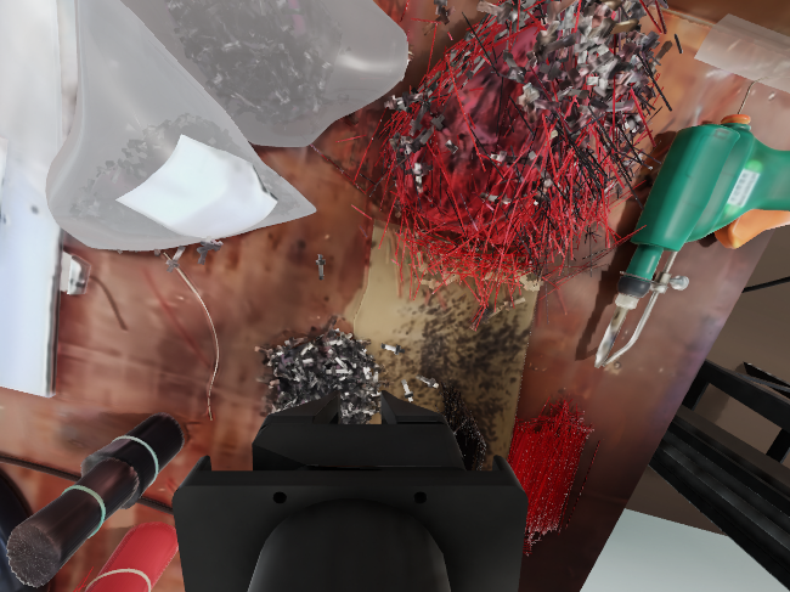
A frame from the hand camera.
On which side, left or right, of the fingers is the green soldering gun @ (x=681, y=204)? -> Right!
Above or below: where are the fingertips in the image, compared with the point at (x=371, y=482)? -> The fingertips appear above the point at (x=371, y=482) in the image.
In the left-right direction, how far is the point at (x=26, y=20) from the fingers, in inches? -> 8.9 inches left, approximately.
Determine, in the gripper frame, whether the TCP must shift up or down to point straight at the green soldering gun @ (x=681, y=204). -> It's up.
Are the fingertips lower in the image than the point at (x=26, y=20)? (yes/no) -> Yes.
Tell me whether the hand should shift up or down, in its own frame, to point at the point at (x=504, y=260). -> Go up.
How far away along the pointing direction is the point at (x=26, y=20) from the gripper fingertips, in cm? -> Looks like 7.8 centimetres.
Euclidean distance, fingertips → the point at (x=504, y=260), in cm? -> It's 14.7 centimetres.
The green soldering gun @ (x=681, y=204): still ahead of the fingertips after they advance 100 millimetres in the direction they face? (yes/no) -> no
